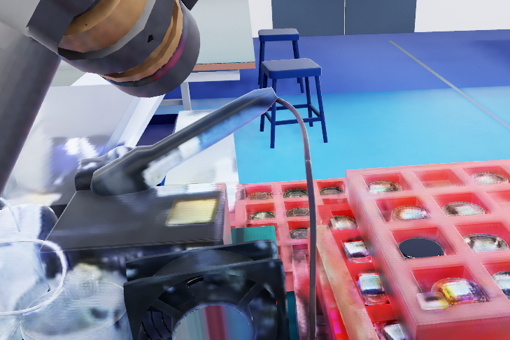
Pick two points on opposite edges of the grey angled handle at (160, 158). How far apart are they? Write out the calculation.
Actual size ≈ 20.0 cm
Opposite edges: (92, 193), (274, 102)
Apparent size = √((274 − 92)² + (193 − 102)²) = 203 px
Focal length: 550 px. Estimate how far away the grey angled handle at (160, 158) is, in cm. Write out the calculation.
Distance from the camera = focal length × actual size / apparent size = 550 × 20.0 / 203 = 54.2 cm
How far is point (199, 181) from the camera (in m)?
1.08
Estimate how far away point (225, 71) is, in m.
1.69
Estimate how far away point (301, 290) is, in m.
0.69
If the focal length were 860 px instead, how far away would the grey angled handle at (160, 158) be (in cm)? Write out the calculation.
Distance from the camera = focal length × actual size / apparent size = 860 × 20.0 / 203 = 84.7 cm
